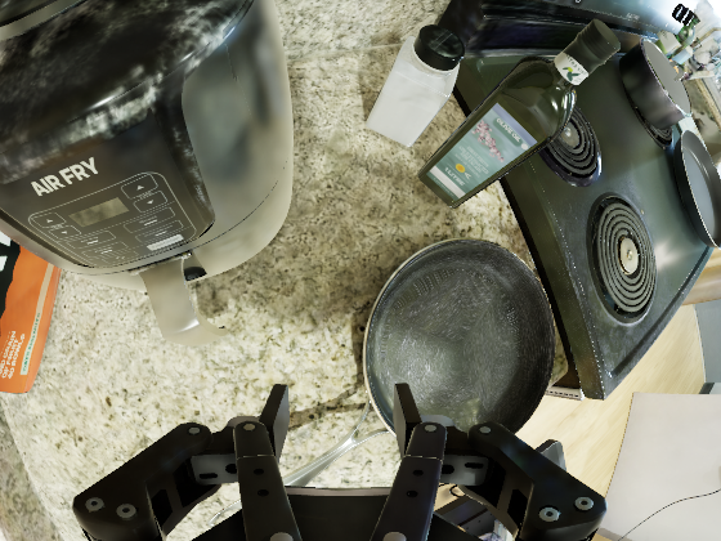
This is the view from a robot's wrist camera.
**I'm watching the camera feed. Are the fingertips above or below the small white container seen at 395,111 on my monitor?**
below

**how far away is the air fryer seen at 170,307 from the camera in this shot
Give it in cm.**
21.7 centimetres

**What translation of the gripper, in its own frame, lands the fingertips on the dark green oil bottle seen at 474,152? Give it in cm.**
right 14.2 centimetres, up 15.7 centimetres, forward 20.6 centimetres

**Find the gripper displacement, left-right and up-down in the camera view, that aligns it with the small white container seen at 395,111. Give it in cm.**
right 6.6 centimetres, up 21.9 centimetres

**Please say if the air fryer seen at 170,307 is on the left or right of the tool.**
left

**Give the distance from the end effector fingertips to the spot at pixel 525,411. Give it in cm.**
36.4 centimetres

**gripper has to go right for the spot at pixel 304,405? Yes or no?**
no

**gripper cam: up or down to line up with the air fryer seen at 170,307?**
up

